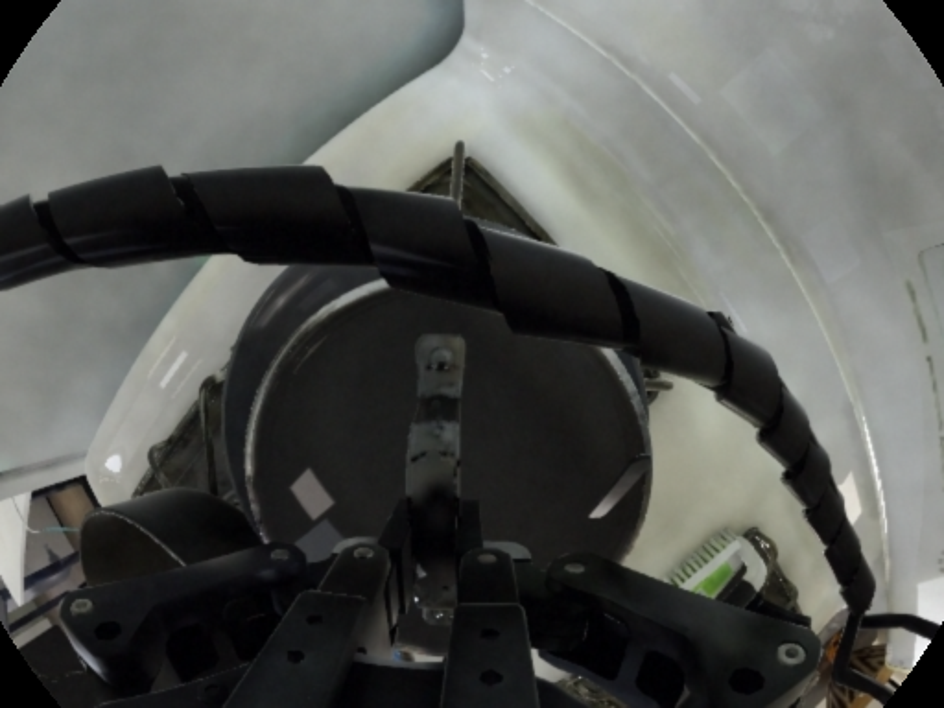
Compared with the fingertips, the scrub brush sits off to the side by 21.2 centimetres right.
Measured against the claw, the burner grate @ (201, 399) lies left.
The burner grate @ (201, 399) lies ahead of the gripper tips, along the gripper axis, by 8.3 centimetres.
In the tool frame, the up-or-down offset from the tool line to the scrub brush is 9.2 centimetres down.
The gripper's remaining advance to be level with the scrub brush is 9.7 centimetres.
